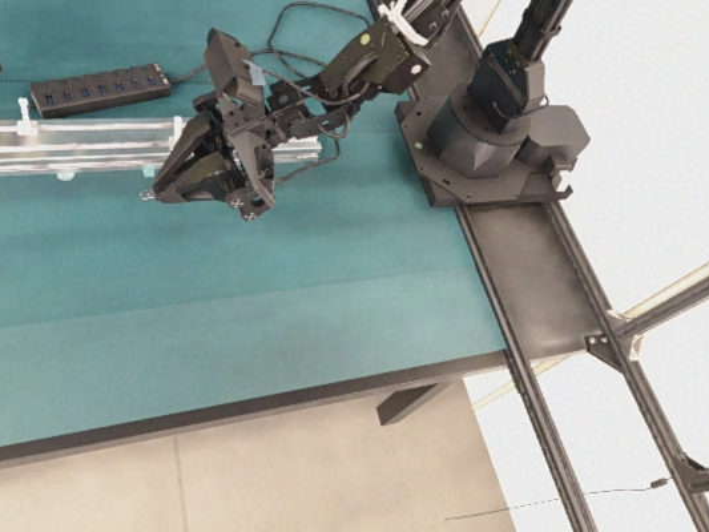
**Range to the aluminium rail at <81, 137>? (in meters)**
About 0.659 metres.

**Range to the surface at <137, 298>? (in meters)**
About 0.613 metres.

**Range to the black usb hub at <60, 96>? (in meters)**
About 0.690 metres.

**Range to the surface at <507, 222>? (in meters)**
About 0.839 metres.

